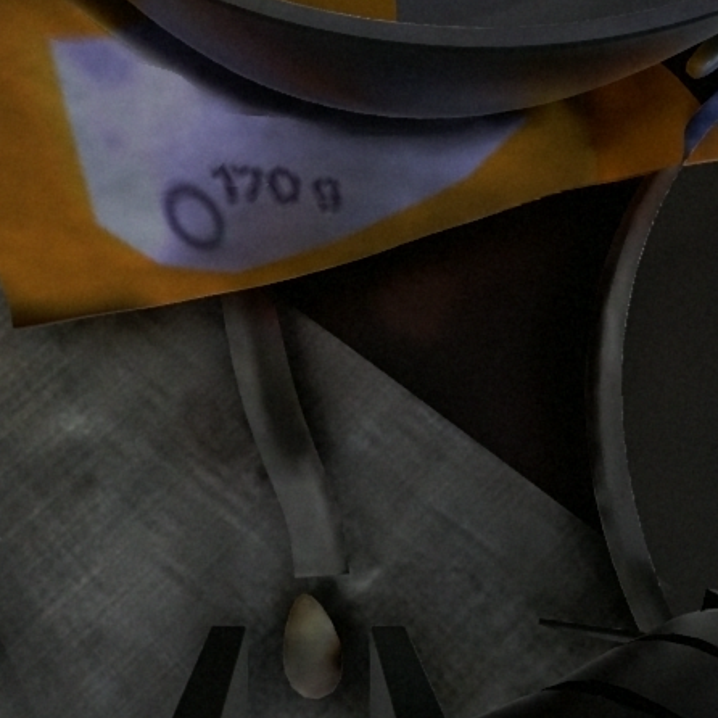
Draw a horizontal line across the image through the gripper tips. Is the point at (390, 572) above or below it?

Above

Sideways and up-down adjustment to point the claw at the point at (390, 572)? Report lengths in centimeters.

Right 1.8 cm; up 1.7 cm

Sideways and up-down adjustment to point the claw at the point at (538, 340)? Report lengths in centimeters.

Right 5.6 cm; up 7.0 cm

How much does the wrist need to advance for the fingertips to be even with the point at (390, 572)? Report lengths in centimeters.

0.9 cm

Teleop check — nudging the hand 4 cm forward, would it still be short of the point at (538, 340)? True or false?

False

